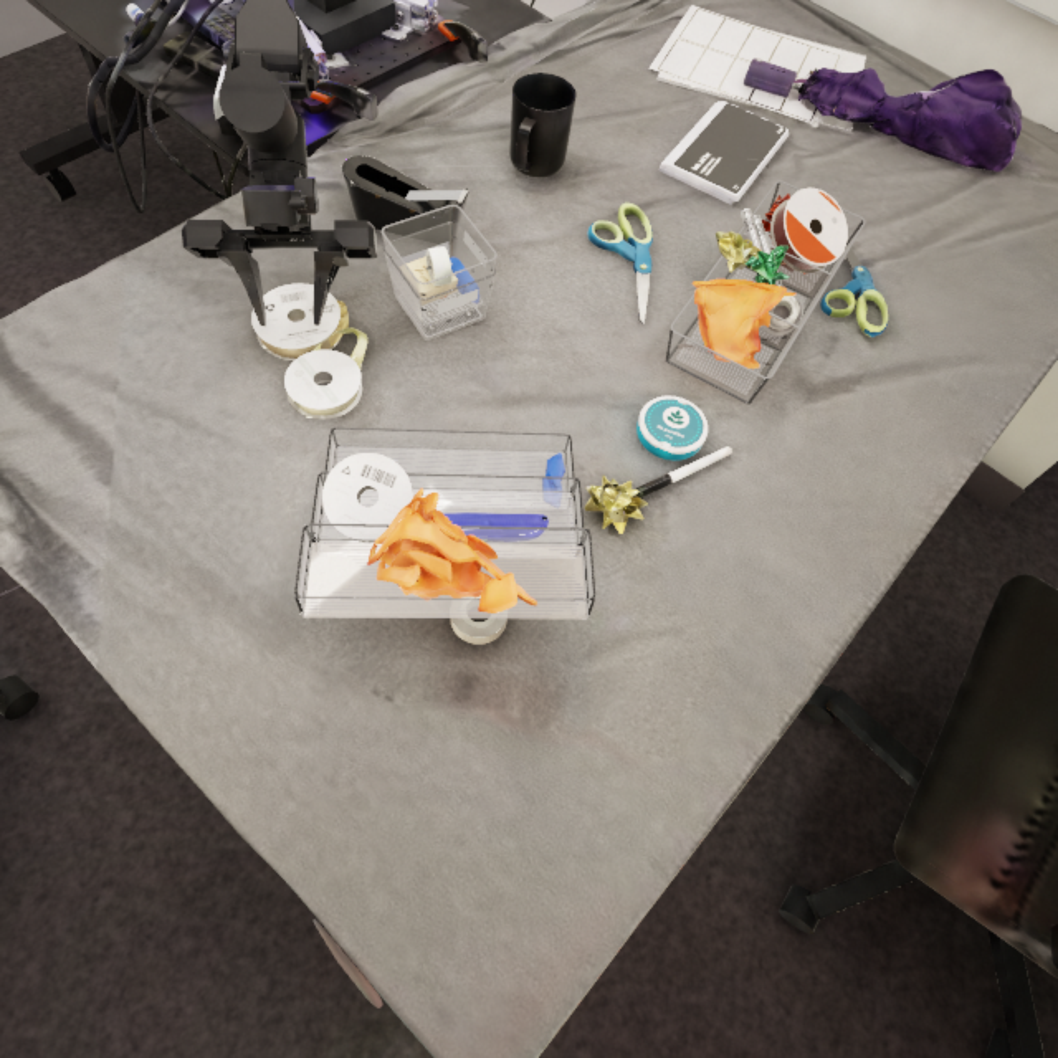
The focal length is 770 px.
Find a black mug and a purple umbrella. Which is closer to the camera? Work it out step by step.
Black mug: at (546, 113), depth ≈ 97.7 cm
Purple umbrella: at (939, 128), depth ≈ 114.5 cm
Depths: 97.7 < 114.5
Closer: black mug
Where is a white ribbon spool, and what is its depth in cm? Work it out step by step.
Location: (334, 394)
Edge pixels: (291, 406), (363, 358)
Size in pixels = √((363 - 291)² + (406 - 358)²) = 87 px
Physical size ≈ 10.0 cm
Distance from the camera = focal length · physical size / size in pixels = 770 · 10.0 / 87 = 88.5 cm
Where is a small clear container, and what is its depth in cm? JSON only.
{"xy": [437, 316], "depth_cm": 87.4}
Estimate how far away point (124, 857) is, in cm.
126.2
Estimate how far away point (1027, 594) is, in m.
1.125
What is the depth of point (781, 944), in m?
1.285
